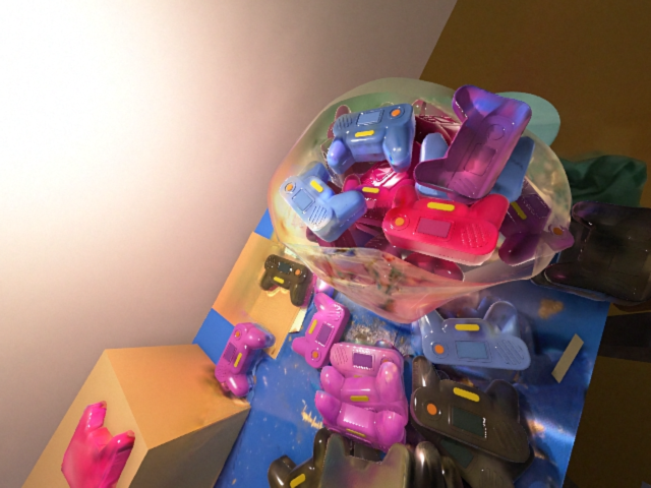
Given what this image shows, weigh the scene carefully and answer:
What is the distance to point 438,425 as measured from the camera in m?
0.235

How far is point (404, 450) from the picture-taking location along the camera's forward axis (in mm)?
239

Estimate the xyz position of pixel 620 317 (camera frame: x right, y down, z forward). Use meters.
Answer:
(0.465, 0.116, 0.337)

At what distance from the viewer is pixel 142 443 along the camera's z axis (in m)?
0.260

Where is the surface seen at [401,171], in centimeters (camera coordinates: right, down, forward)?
(9.9, -9.5, 28.0)

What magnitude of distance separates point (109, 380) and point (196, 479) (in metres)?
0.205

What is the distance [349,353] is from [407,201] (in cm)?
24.1

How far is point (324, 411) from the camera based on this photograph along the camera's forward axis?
0.919ft

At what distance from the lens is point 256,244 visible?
53.6 cm

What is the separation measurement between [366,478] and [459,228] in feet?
0.948

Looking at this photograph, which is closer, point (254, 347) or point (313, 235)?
point (313, 235)

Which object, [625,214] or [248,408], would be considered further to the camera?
[248,408]

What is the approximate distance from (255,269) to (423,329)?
0.372m

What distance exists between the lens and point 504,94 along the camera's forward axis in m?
0.887

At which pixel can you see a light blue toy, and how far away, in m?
(466,346), 0.261 m

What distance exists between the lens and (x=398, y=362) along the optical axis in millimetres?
301

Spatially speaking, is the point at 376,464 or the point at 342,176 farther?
the point at 342,176

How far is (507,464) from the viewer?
22.8 cm

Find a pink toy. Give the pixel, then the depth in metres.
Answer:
[451, 238], 0.212 metres
